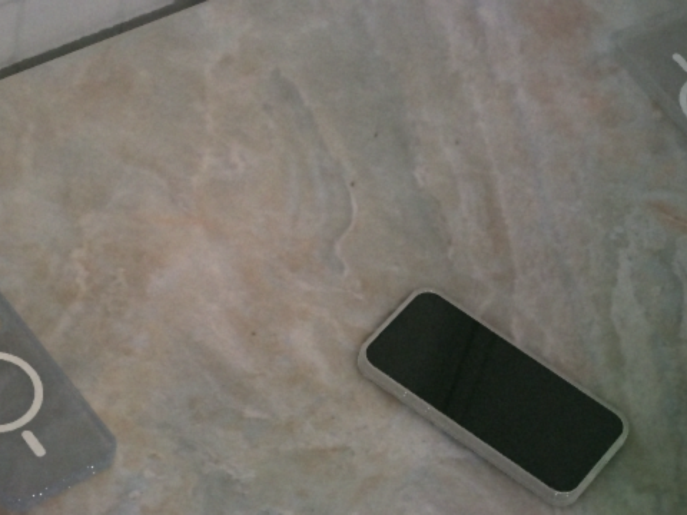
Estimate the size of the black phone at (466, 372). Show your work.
Real size ~ 14.4 cm
Opposite edges: (391, 322), (598, 460)
Apparent size = sqrt((598 - 391)**2 + (460 - 322)**2) = 249 px
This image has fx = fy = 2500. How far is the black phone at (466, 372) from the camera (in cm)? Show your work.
Distance from the camera = focal length * real size / apparent size = 2500 * 14.4 / 249 = 144.6 cm
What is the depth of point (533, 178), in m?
1.559
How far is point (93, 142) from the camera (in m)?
1.533
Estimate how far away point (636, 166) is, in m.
1.576
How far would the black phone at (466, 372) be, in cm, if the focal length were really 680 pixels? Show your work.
Distance from the camera = focal length * real size / apparent size = 680 * 14.4 / 249 = 39.3 cm
